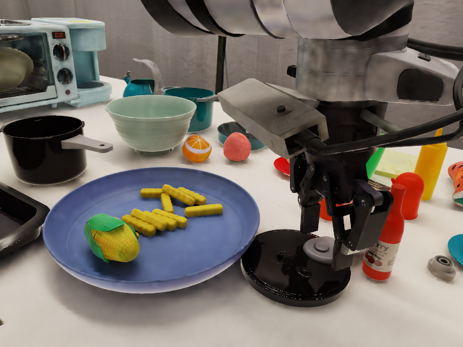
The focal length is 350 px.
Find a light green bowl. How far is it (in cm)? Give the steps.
Pixel: (146, 129)
Opposite edges: (115, 125), (189, 125)
Size in pixels = 189 - 115 = 74 px
True size: about 13.2 cm
Depth = focal length * true size / size in pixels = 350 * 13.2 / 74 = 62.4 cm
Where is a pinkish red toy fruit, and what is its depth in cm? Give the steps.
Pixel: (236, 144)
Opposite edges: (229, 160), (245, 136)
Size in pixels = sqrt((245 - 229)^2 + (160 - 136)^2) = 29 px
True size: about 5.3 cm
Depth = focal length * true size / size in pixels = 350 * 5.3 / 29 = 64.0 cm
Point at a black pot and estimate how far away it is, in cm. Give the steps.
Pixel: (49, 141)
Opposite edges: (9, 156), (101, 140)
Size in pixels = sqrt((101 - 9)^2 + (156 - 140)^2) = 93 px
True size: about 13.8 cm
Depth = focal length * true size / size in pixels = 350 * 13.8 / 93 = 51.9 cm
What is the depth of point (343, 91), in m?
0.274
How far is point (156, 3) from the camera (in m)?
0.238
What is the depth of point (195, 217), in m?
0.476
